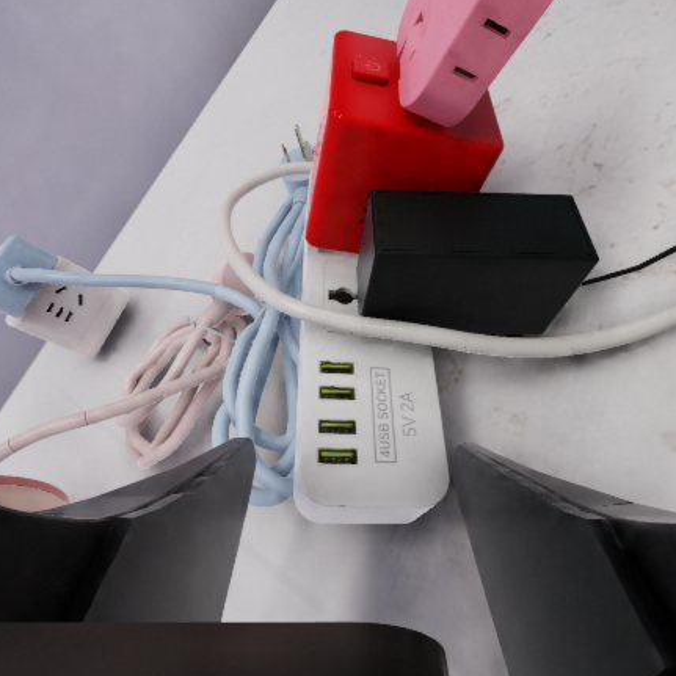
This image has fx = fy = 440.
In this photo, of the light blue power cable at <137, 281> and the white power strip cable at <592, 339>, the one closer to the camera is the white power strip cable.
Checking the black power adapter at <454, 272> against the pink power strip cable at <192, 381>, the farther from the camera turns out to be the pink power strip cable.
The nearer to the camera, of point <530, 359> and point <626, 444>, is point <626, 444>.
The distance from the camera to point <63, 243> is 440 mm.
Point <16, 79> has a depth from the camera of 381 mm.
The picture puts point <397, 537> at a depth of 171 mm.
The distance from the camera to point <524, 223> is 142 mm.
